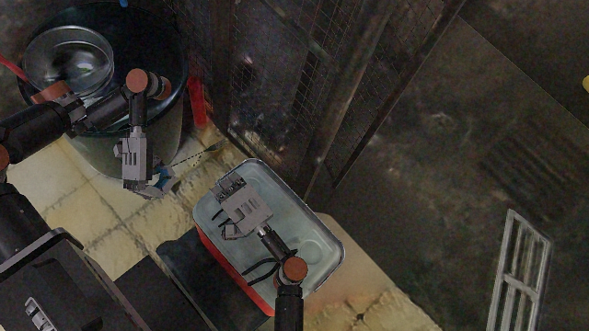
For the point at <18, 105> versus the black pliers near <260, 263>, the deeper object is the point at <18, 105>.
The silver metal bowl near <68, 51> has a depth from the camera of 1.80 m.
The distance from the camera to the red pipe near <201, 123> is 2.48 m.
